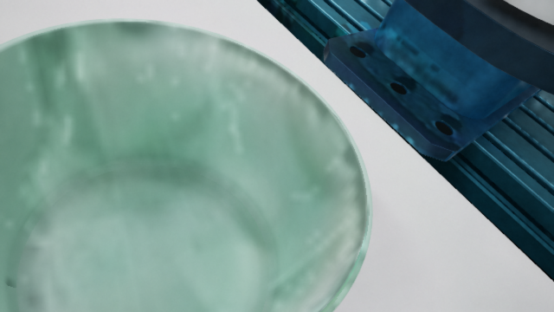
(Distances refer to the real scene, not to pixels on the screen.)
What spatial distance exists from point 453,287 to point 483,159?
14.4 centimetres

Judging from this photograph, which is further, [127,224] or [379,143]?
[379,143]

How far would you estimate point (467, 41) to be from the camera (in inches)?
10.06

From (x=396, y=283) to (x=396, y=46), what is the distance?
0.206 meters

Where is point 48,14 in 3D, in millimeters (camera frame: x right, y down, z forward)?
(-150, -93, 256)

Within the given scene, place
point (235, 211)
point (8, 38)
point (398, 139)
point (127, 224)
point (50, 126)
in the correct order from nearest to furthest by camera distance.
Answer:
point (50, 126), point (127, 224), point (235, 211), point (8, 38), point (398, 139)

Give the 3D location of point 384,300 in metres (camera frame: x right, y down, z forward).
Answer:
(0.055, 0.073, 0.197)

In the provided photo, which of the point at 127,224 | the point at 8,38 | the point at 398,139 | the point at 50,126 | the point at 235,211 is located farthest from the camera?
the point at 398,139

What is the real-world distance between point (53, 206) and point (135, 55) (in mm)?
75

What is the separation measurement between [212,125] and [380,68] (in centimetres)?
18.9

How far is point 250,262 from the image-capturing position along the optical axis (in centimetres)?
18.4

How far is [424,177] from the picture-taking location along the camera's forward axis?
270mm

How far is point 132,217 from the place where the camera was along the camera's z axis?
0.585 feet

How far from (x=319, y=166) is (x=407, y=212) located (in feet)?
0.369

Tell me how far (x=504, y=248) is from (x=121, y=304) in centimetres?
22.8

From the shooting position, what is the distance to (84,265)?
159 mm

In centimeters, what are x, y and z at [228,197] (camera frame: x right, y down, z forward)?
(-2.5, 2.1, 20.2)

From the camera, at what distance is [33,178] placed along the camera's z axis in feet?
0.503

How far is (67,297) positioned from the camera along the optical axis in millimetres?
150

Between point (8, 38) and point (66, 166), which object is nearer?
point (66, 166)

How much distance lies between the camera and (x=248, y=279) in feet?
0.584

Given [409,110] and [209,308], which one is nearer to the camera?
[209,308]

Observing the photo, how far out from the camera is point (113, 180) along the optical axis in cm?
18.8
